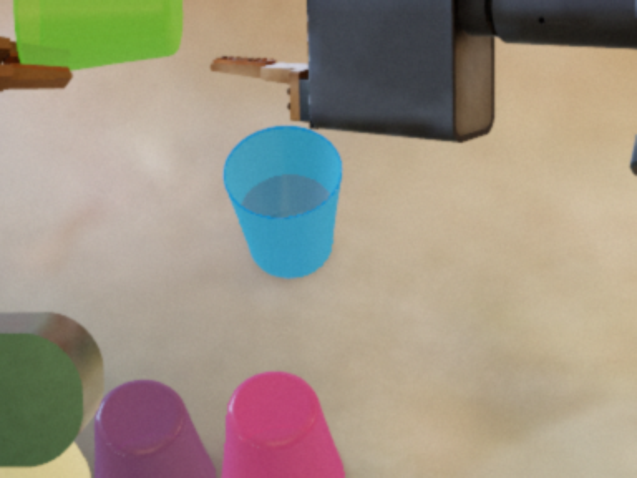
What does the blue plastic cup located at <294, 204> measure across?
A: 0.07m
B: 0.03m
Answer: A
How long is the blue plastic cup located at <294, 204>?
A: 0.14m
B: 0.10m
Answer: B
